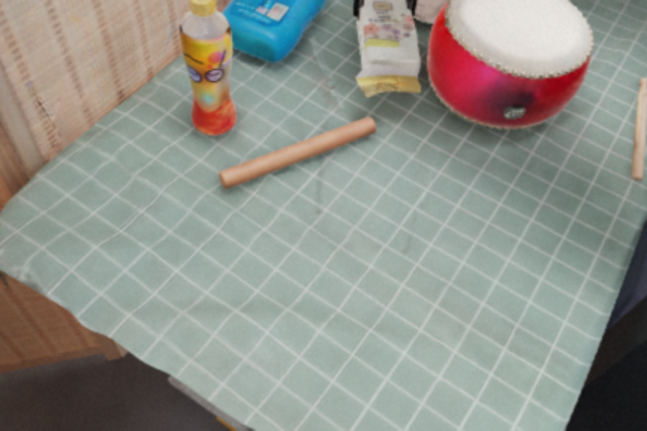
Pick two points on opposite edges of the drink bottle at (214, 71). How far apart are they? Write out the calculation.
Actual size ~ 5.4 cm
Edge pixels: (188, 73), (230, 71)
Apparent size = sqrt((230 - 188)**2 + (73 - 71)**2) = 42 px
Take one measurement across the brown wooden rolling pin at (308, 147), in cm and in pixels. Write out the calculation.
Actual size ~ 24.5 cm
Edge pixels: (220, 181), (375, 123)
Apparent size = sqrt((375 - 220)**2 + (181 - 123)**2) = 165 px
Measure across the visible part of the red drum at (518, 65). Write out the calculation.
Actual size ~ 22.9 cm
Edge pixels: (427, 65), (588, 65)
Apparent size = 588 - 427 = 161 px
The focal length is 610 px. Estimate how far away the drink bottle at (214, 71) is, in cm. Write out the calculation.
Distance from the camera = focal length * actual size / apparent size = 610 * 5.4 / 42 = 78.4 cm
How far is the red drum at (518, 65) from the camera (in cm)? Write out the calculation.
Distance from the camera = focal length * actual size / apparent size = 610 * 22.9 / 161 = 86.8 cm
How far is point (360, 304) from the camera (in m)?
0.75
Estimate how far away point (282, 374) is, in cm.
68.9
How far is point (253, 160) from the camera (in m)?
0.83
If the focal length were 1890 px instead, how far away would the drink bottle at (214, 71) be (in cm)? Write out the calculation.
Distance from the camera = focal length * actual size / apparent size = 1890 * 5.4 / 42 = 243.0 cm
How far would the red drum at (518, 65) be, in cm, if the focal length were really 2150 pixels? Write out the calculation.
Distance from the camera = focal length * actual size / apparent size = 2150 * 22.9 / 161 = 305.8 cm
